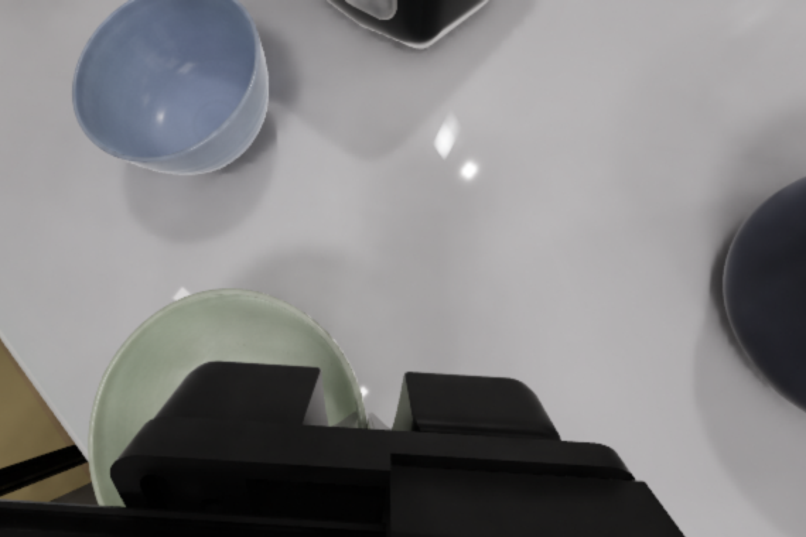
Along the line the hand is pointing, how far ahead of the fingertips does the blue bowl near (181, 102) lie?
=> 189 mm
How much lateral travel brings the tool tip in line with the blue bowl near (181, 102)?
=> 158 mm left
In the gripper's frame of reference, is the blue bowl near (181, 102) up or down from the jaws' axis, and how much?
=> 144 mm up
